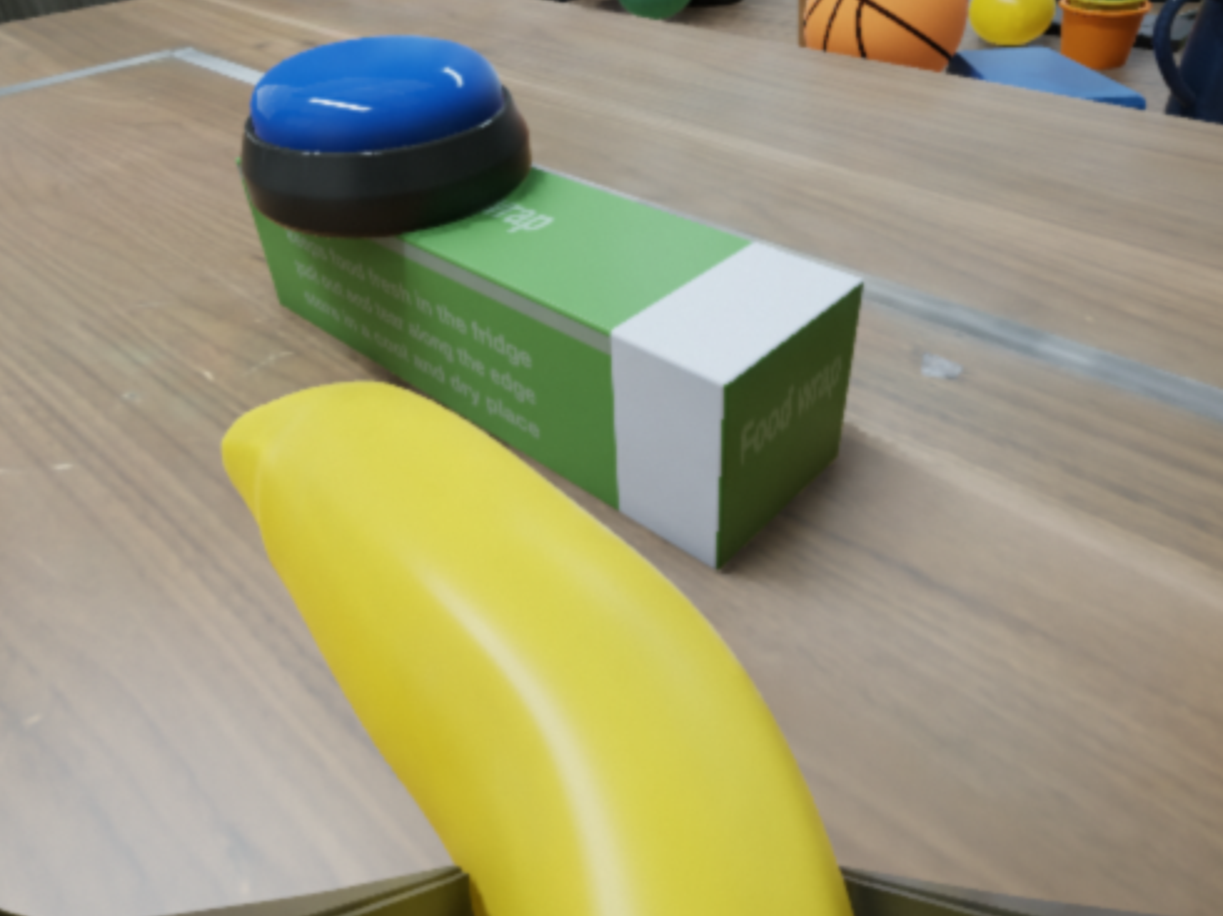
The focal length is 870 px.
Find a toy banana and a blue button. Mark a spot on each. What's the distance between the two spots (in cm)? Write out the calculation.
Toy banana: pixel (577, 757), depth ≈ 8.0 cm
Blue button: pixel (328, 146), depth ≈ 23.6 cm
Gap in the image plane ≈ 12.6 cm
Depth gap = 23.6 − 8.0 = 15.6 cm
Straight-line distance = √(gap in the image plane² + depth gap²) = √(12.6² + 15.6²) = 20.1 cm
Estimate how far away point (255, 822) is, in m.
0.171
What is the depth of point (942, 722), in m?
0.183
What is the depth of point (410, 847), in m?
0.166
